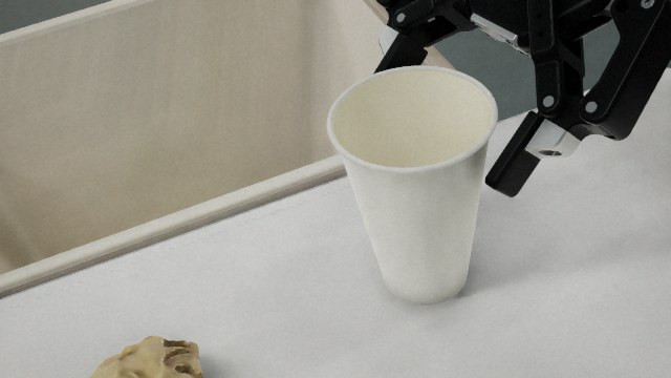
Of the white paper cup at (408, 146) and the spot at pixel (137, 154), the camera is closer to the white paper cup at (408, 146).
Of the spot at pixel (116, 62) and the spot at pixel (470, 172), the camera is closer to the spot at pixel (470, 172).
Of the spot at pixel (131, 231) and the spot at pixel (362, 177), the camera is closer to the spot at pixel (362, 177).
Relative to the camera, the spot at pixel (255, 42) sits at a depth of 800 mm.
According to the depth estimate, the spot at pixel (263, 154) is 877 mm from the camera.
